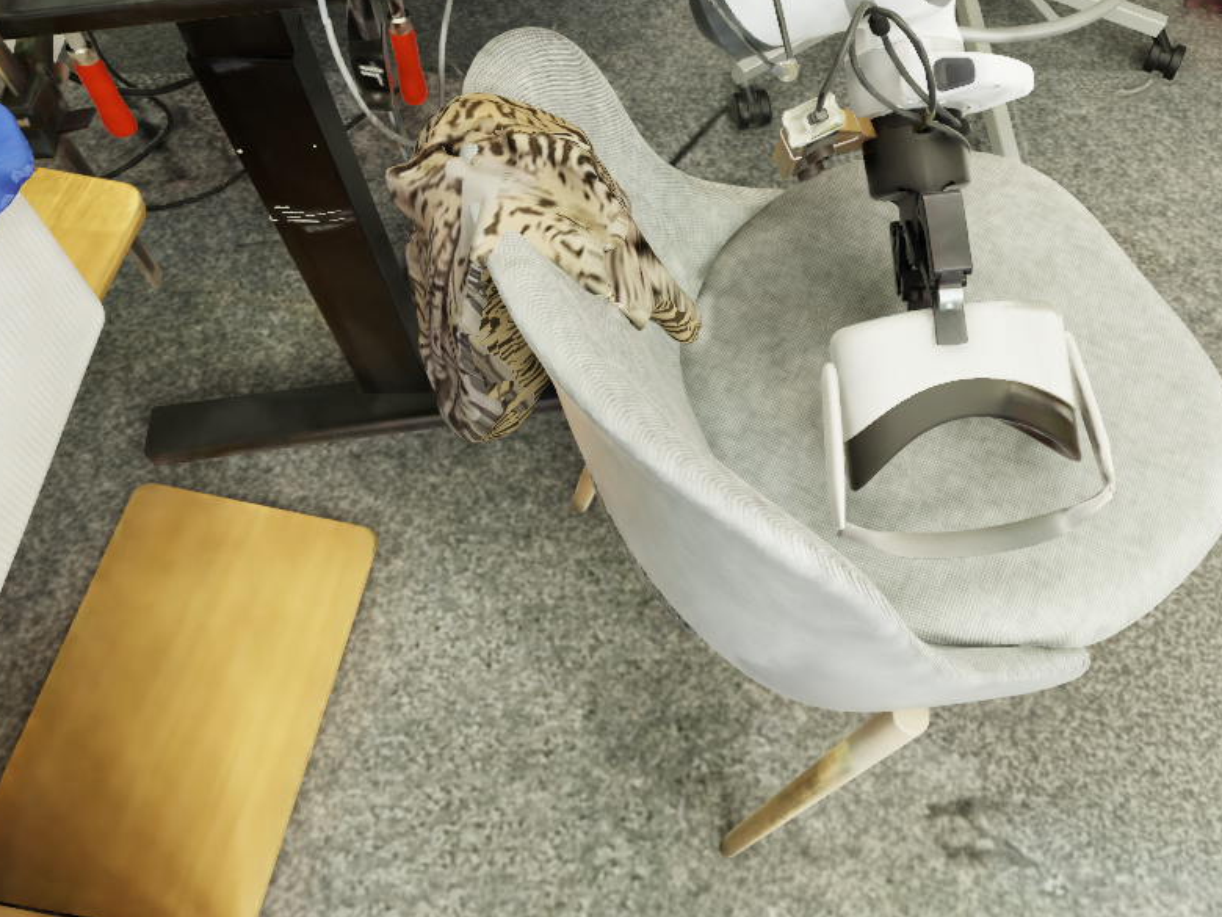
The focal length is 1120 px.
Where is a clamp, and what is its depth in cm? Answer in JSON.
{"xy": [367, 28], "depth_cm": 74.2}
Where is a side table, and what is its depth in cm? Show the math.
Pixel: (157, 677)
Opposite edges: (48, 674), (308, 758)
Span in the image = √((308 - 48)² + (758 - 674)²) = 273 px
True span ≈ 30.8 cm
Depth = focal length × true span / span in the image = 1120 × 30.8 / 273 = 126.4 cm
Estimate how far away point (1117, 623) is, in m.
0.832
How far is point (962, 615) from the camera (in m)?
0.830
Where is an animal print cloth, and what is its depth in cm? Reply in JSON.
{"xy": [520, 162], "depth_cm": 59.6}
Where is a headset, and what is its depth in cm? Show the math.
Pixel: (926, 384)
Opposite edges: (825, 450), (1099, 410)
Span in the image = √((1099 - 825)² + (450 - 410)²) = 277 px
True span ≈ 19.5 cm
Depth = focal length × true span / span in the image = 1120 × 19.5 / 277 = 78.8 cm
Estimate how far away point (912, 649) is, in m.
0.648
